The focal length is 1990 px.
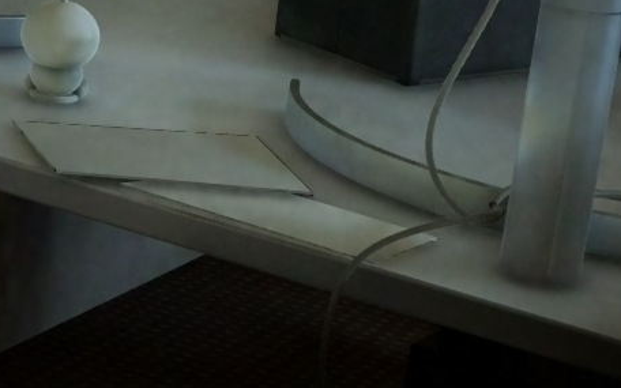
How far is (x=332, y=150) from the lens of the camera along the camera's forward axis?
1146 millimetres

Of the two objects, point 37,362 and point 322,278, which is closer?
point 322,278

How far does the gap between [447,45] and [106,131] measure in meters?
0.322

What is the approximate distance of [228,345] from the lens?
3024 mm

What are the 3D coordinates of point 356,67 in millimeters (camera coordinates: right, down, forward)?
(32, -89, 1407)

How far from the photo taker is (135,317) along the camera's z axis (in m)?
3.078

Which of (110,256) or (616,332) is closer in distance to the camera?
(616,332)

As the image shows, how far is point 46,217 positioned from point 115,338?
0.230 metres

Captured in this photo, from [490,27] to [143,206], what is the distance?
442 mm

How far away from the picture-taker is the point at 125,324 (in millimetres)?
3046

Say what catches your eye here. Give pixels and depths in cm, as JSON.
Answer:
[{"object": "notepad", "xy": [76, 144], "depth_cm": 111.4}]

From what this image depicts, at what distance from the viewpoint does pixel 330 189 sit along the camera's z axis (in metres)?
1.114

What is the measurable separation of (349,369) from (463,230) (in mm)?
1937

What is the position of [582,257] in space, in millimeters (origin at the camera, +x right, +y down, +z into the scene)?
(138, 32, 1013)

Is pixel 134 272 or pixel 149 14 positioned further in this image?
pixel 134 272

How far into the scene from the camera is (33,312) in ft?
9.558

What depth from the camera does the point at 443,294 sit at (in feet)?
3.219

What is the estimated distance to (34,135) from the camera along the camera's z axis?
3.683ft
